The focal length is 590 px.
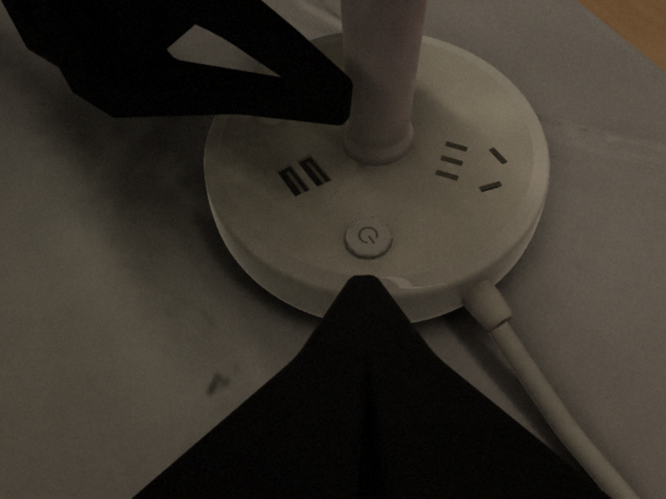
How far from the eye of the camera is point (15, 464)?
0.181 meters

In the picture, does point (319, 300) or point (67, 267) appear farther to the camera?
point (67, 267)

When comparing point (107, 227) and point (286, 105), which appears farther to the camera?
point (107, 227)

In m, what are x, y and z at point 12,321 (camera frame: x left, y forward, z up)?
(0.108, 0.205, -0.025)

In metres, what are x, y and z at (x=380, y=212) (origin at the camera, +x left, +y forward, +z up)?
(-0.015, 0.186, 0.012)

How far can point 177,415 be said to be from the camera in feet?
0.611

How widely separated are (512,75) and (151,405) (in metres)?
0.198

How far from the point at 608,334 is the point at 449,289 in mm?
63

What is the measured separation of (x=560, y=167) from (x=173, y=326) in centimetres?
15.8

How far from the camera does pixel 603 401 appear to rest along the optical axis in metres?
0.183

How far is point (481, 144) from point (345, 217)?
5.5 centimetres

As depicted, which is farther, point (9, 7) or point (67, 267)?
point (67, 267)

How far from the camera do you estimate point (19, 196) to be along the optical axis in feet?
0.763

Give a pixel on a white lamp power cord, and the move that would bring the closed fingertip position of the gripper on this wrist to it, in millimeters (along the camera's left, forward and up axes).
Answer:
(523,361), offset (-51, 74, -24)

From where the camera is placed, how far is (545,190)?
18.9 centimetres

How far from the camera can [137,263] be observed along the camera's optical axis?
0.215m

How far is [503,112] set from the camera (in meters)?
0.206

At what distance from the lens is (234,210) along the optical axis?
0.618 feet
